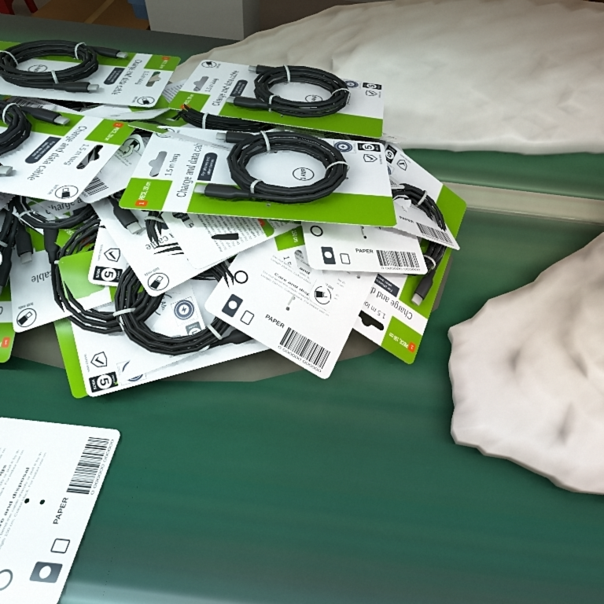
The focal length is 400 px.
| the spot at x=483, y=44 depth | 58.8 centimeters |
| how much farther the spot at x=470, y=128 is than the spot at x=124, y=548 | 30.2 centimeters |
| the packaged black cable seen at x=185, y=180 z distance from camera | 27.7 centimeters |
| distance camera to the spot at x=38, y=286 | 28.7 centimeters |
| distance from the packaged black cable seen at x=185, y=180 to the spot at x=470, y=128 | 43.0 centimeters |
| viewer distance to the spot at x=4, y=598 | 21.9 centimeters |
